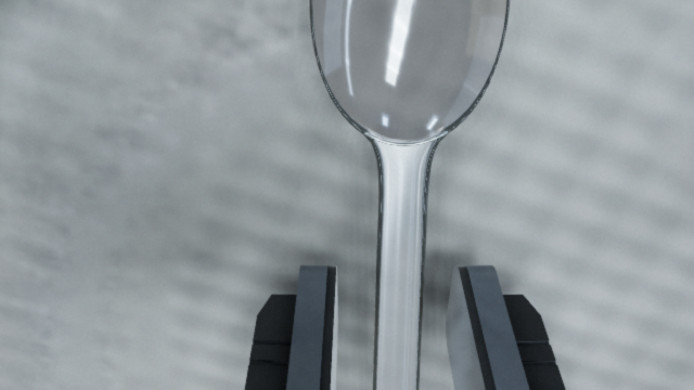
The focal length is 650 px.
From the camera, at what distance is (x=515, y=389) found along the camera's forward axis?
9.6cm

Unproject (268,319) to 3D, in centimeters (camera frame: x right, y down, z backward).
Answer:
(-1.4, 2.2, -11.2)

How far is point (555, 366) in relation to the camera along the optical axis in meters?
0.10

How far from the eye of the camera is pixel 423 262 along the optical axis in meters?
0.12

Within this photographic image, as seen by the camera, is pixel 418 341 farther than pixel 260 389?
Yes

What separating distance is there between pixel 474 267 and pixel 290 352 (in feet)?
0.12

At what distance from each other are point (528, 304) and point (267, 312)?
0.05m

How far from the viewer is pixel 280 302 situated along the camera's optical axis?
4.52 inches

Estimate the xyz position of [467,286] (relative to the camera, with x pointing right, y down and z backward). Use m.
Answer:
(0.021, 0.016, -0.113)

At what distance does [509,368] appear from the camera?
0.10 metres

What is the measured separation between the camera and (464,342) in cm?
11.2

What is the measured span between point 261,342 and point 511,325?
0.136 feet

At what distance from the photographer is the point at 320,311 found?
10.8cm

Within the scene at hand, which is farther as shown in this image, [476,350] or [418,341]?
[418,341]

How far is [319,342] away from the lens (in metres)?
0.10

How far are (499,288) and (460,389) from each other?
20mm

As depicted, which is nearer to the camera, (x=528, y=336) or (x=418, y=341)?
(x=528, y=336)

